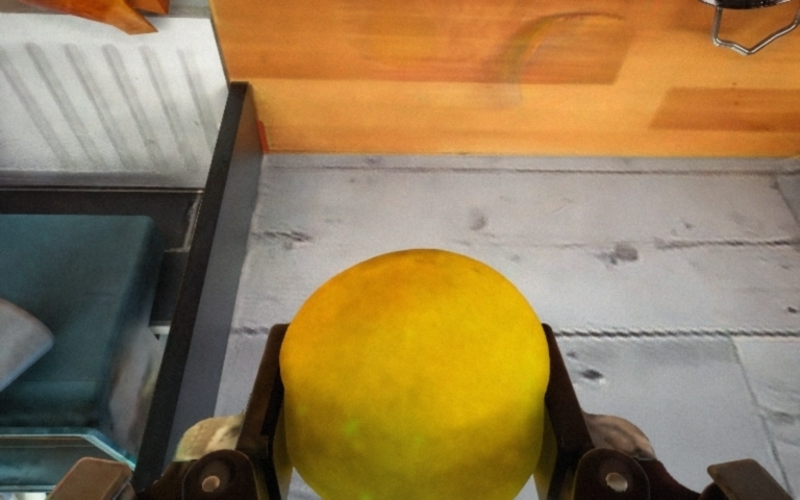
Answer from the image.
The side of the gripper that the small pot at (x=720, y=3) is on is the right.
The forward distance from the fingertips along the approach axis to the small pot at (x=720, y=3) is 5.2 in.
